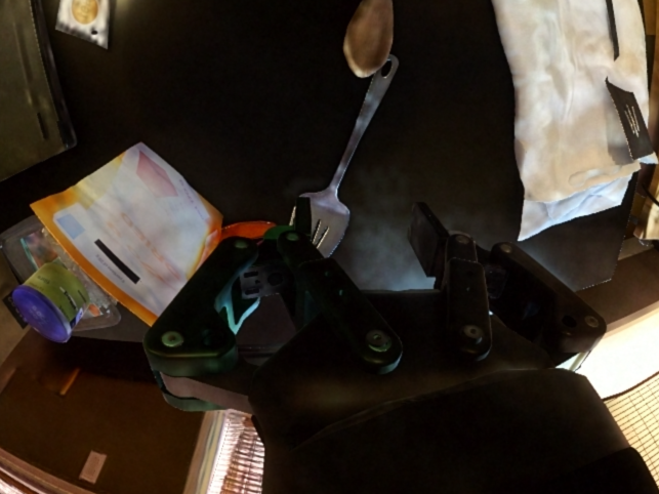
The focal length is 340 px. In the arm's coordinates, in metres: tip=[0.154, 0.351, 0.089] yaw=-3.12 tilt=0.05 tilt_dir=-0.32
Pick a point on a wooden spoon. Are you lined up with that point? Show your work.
Wooden spoon: pixel (377, 27)
Where the gripper would land: (340, 136)
Error right in the picture ≈ 0.029 m
Error up in the picture ≈ 0.113 m
Picture right, in the arm's axes = (cos(yaw), sin(yaw)) = (cos(-3.12), sin(-3.12)) = (-1.000, -0.022)
Picture up, in the arm's axes = (-sin(yaw), cos(yaw)) = (0.022, -1.000)
Move = error right × picture right + error up × picture up = 0.029 × (-1.000, -0.022) + 0.113 × (0.022, -1.000) = (-0.027, -0.114) m
Target = tip + move = (0.154, 0.351) + (-0.027, -0.114) = (0.127, 0.237) m
Distance to move = √((-0.027)² + (-0.114)²) = 0.117 m
Lined up (within 0.02 m)? 0.117 ≥ 0.02, so no
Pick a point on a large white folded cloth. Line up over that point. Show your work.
Large white folded cloth: pixel (560, 182)
Where the gripper would land: (340, 136)
Error right in the picture ≈ 0.257 m
Error up in the picture ≈ -0.018 m
Picture right, in the arm's axes = (cos(yaw), sin(yaw)) = (cos(-3.12), sin(-3.12)) = (-1.000, -0.022)
Picture up, in the arm's axes = (-sin(yaw), cos(yaw)) = (0.022, -1.000)
Move = error right × picture right + error up × picture up = 0.257 × (-1.000, -0.022) + (-0.018) × (0.022, -1.000) = (-0.257, 0.012) m
Target = tip + move = (0.154, 0.351) + (-0.257, 0.012) = (-0.103, 0.363) m
Distance to move = √((-0.257)² + 0.012²) = 0.257 m
Lined up before the move (within 0.02 m)? 0.257 ≥ 0.02, so no
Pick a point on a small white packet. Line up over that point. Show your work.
Small white packet: pixel (92, 12)
Where the gripper would land: (340, 136)
Error right in the picture ≈ -0.280 m
Error up in the picture ≈ 0.143 m
Picture right, in the arm's axes = (cos(yaw), sin(yaw)) = (cos(-3.12), sin(-3.12)) = (-1.000, -0.022)
Picture up, in the arm's axes = (-sin(yaw), cos(yaw)) = (0.022, -1.000)
Move = error right × picture right + error up × picture up = -0.280 × (-1.000, -0.022) + 0.143 × (0.022, -1.000) = (0.283, -0.137) m
Target = tip + move = (0.154, 0.351) + (0.283, -0.137) = (0.437, 0.214) m
Distance to move = √(0.283² + (-0.137)²) = 0.314 m
Lined up before the move (within 0.02 m)? 0.314 ≥ 0.02, so no
